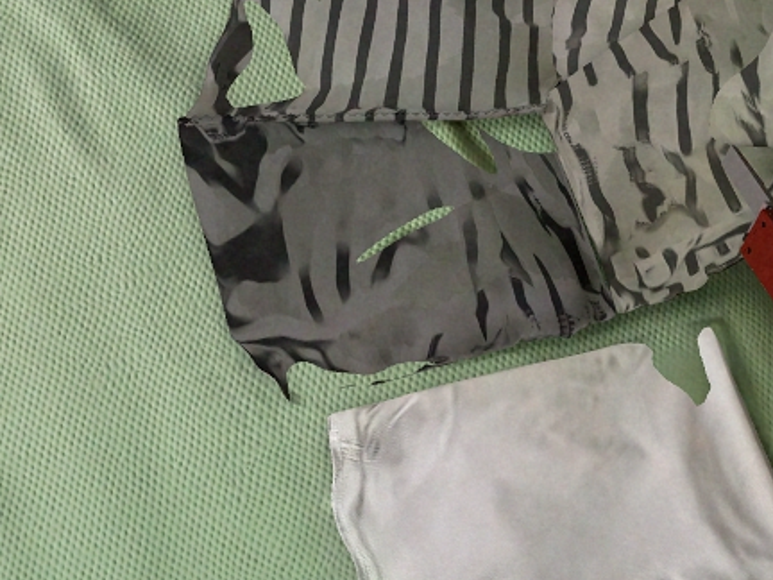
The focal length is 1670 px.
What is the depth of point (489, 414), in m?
1.39
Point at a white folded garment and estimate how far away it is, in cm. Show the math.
Position in the image: (475, 571)
Opposite edges: (356, 568), (769, 460)
Size in pixels = √((769 − 356)² + (568 − 460)²) = 427 px
Physical size ≈ 35.1 cm
Depth = focal length × physical size ÷ size in pixels = 1670 × 35.1 ÷ 427 = 137.3 cm
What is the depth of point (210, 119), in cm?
145.8
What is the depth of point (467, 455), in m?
1.38
